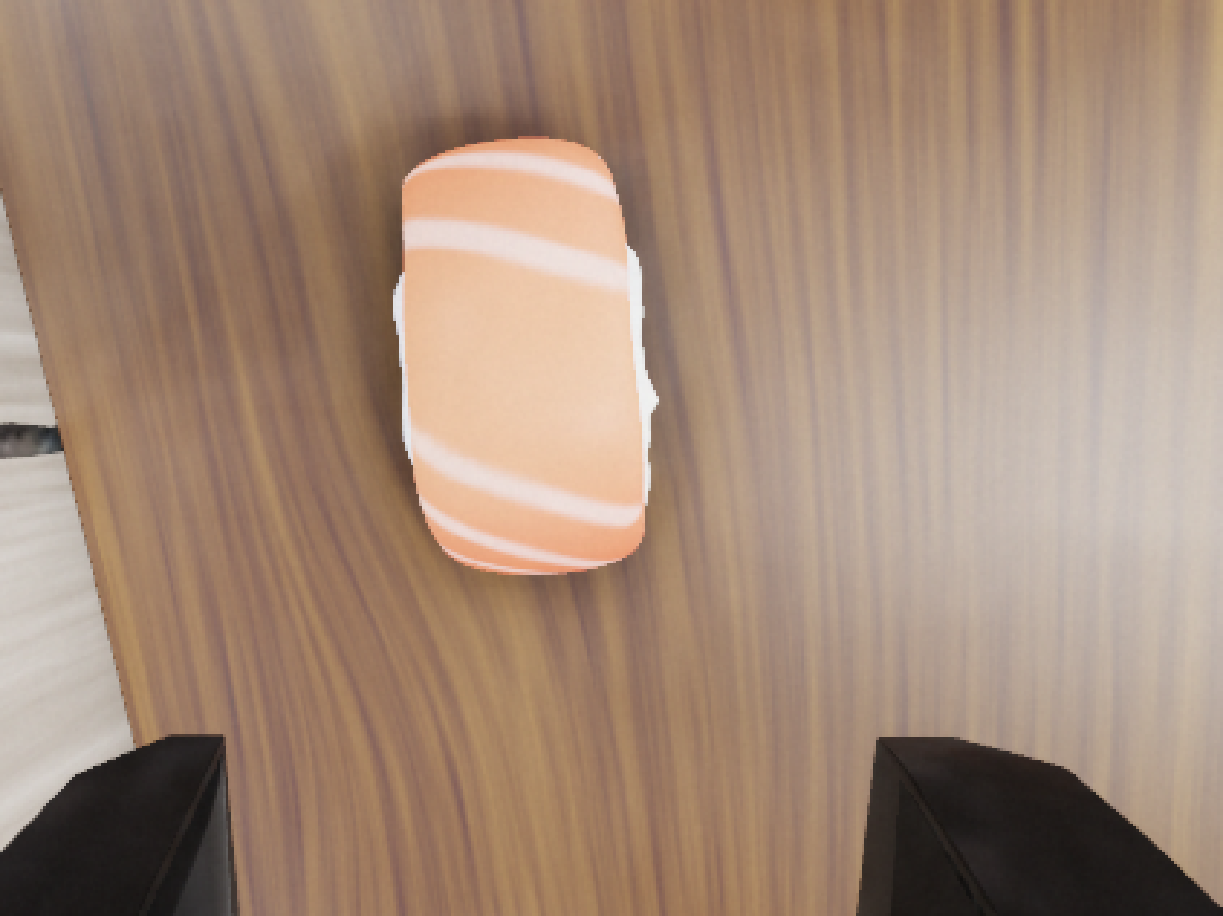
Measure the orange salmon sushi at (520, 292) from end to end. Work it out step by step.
True size ~ 5.9 cm
Opposite edges: (509, 138), (542, 574)
Apparent size = sqrt((542 - 509)**2 + (574 - 138)**2) = 437 px
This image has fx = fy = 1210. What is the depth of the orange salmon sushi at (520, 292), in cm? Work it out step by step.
Depth = focal length * true size / apparent size = 1210 * 5.9 / 437 = 16.3 cm
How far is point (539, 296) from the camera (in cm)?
14.8
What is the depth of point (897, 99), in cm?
15.8
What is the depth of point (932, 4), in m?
0.154
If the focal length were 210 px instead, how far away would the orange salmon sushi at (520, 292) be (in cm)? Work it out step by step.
Depth = focal length * true size / apparent size = 210 * 5.9 / 437 = 2.8 cm
